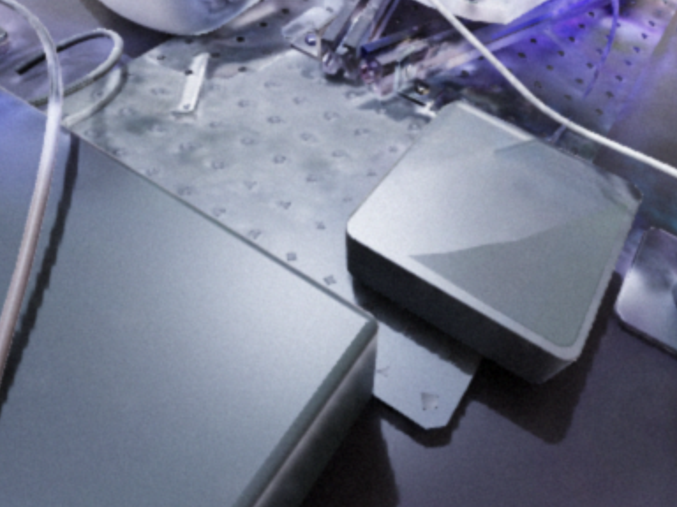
The small computer at (436,233) is how far from the camera (millimeters)?
190

Would pixel (550,266) be more than 400 mm from the camera in this shot? (Y/N)
N

depth from camera for pixel (559,414)
(Unit: millimeters)
189

Quick one: pixel (651,120) or pixel (18,504), which is farther out from the camera?
pixel (651,120)

In this image, is pixel (656,448) over 260 mm away from the camera? (Y/N)
N

Pixel (178,37) is how far from the camera (millimeters)?
342

